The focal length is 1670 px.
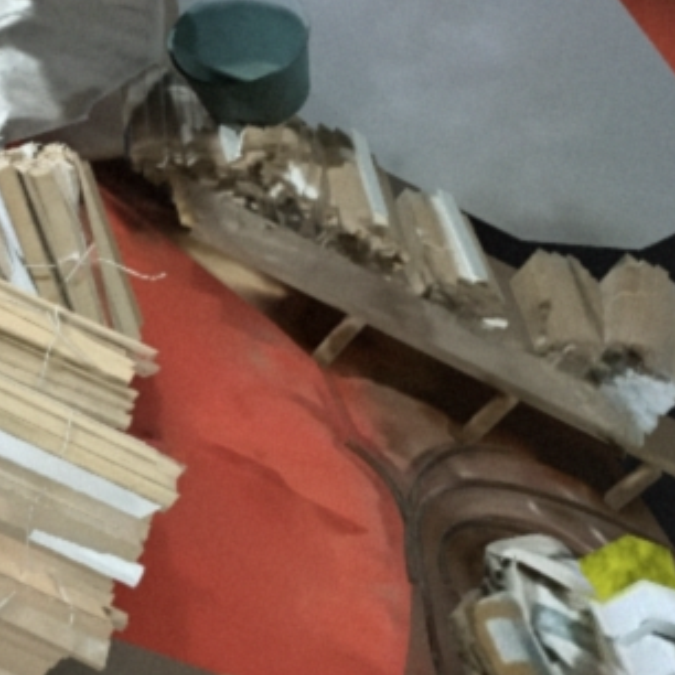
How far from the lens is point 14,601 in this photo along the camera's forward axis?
8.456 feet

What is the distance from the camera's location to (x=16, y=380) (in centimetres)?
279.0

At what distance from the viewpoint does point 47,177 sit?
3.132 metres

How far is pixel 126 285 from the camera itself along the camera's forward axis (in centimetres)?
338.6

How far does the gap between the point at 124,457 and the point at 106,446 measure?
35mm

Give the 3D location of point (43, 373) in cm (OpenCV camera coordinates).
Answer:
(-49.9, 6.1, 280.1)

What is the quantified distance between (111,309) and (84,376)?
1.461ft

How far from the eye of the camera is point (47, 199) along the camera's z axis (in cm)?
313.5

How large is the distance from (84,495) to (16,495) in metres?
0.114

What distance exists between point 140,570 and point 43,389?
0.357m

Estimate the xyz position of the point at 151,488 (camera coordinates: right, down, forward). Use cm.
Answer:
(-30.6, 24.8, 272.3)

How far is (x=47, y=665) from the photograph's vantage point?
2.629 m

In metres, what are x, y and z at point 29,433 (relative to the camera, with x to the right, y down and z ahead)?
(-0.488, 0.152, 2.616)

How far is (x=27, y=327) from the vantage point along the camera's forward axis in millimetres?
2813

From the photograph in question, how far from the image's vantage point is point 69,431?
2.684m

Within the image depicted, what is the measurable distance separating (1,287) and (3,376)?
261 mm

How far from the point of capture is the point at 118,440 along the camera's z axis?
9.011 feet
